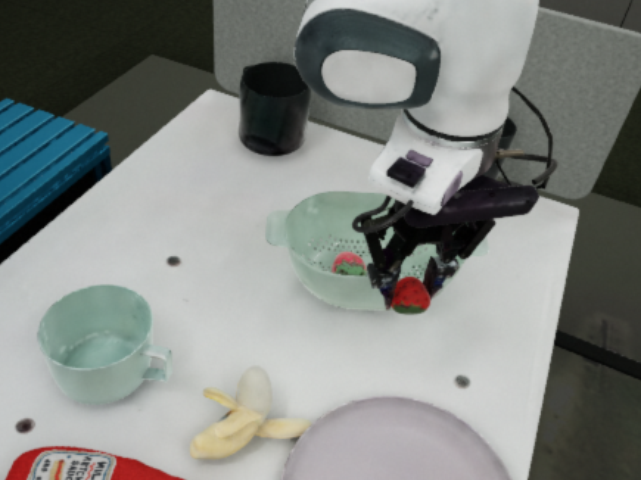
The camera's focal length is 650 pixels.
I'm wondering how far the green cup located at (84, 354) is from the big black cup located at (261, 102). 501 millimeters
Which one is more distant from the lens: the green cup located at (84, 354) or the red strawberry located at (417, 298)? The green cup
Compare the depth of the big black cup located at (261, 102) and the red ketchup bottle located at (77, 476); which is closer to the camera? The red ketchup bottle
